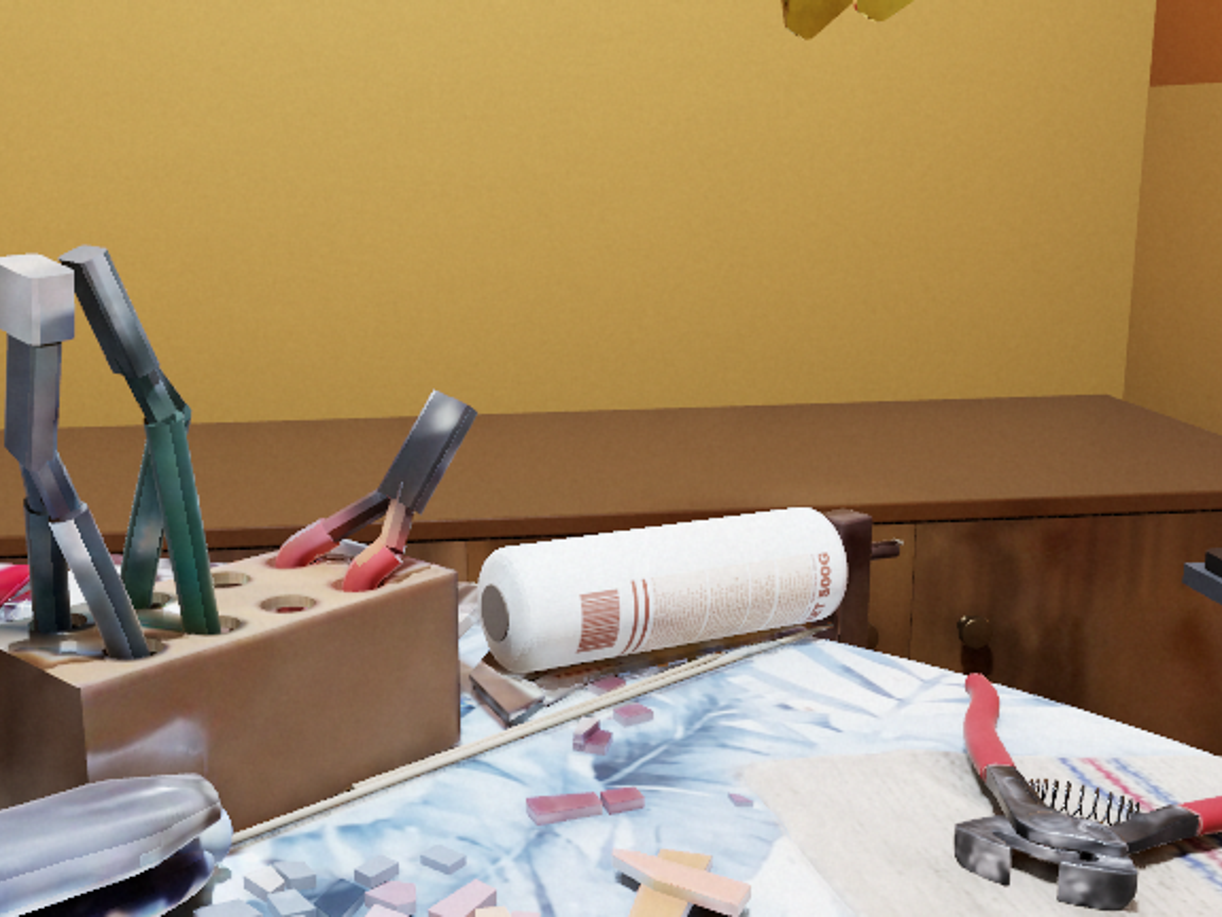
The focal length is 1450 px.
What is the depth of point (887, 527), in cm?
136.3
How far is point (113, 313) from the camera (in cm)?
49.0
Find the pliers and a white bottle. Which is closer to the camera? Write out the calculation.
Pliers: pixel (49, 538), depth ≈ 52.1 cm
White bottle: pixel (575, 601), depth ≈ 67.5 cm
Comparison: 52.1 < 67.5
Closer: pliers
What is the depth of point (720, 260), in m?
1.799
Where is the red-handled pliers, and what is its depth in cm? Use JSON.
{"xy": [427, 468], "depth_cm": 60.3}
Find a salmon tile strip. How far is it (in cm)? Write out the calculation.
Pixel: (686, 881)
Edge pixels: (611, 862), (747, 902)
Size in pixels = √((747 − 611)² + (902 − 862)²) = 142 px
Actual size ≈ 5.2 cm
Depth = focal length × actual size ÷ size in pixels = 1450 × 5.2 ÷ 142 = 53.1 cm
